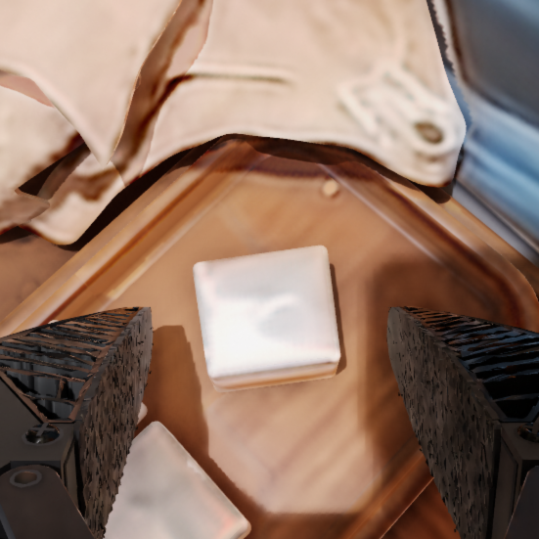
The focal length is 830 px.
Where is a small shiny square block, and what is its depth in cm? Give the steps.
Location: (248, 328)
Edges: (201, 328), (334, 310)
Apparent size = sqrt((334 - 201)**2 + (328 - 310)**2) = 134 px
True size ~ 3.1 cm
Distance = focal length * true size / apparent size = 830 * 3.1 / 134 = 19.2 cm
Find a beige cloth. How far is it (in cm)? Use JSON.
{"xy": [84, 37], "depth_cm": 19.4}
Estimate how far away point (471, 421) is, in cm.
12.9
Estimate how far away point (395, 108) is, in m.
0.20
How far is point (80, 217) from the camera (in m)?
0.22
